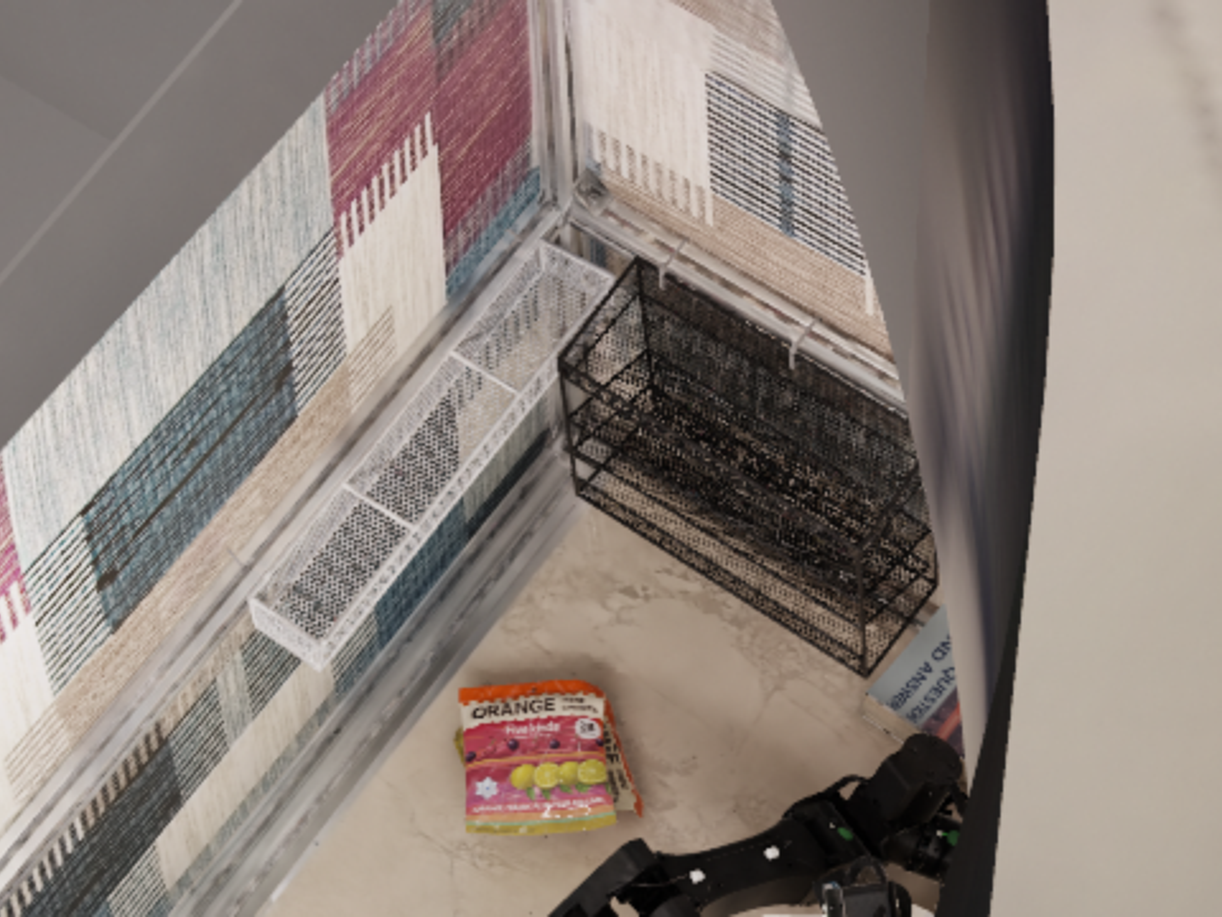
Input: What is the width of the snack bag at pixel (x=548, y=755)?
(A) 0.22 m
(B) 0.04 m
(C) 0.13 m
(D) 0.07 m
Output: (C)
Input: Work out how far the white wire basket at pixel (x=271, y=615) is from the snack bag at pixel (x=548, y=755).
(A) 0.69 m
(B) 0.39 m
Output: (B)
